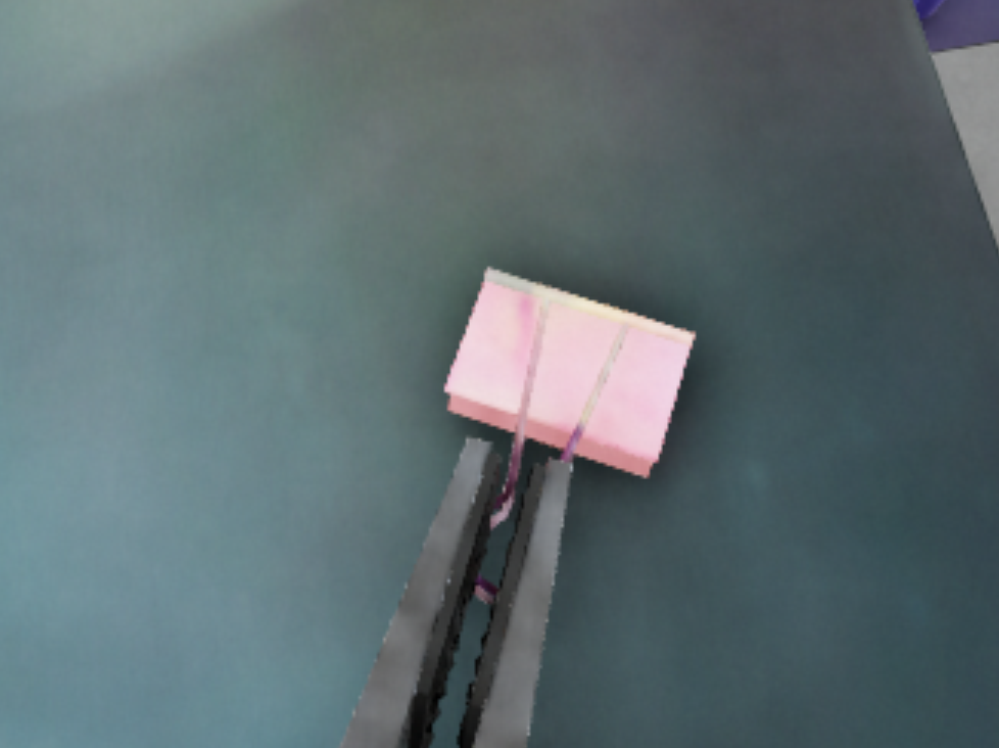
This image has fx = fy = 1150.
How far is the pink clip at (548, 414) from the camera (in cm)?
22.0
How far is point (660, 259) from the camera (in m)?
0.250
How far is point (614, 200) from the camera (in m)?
0.256
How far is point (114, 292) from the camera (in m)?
0.252
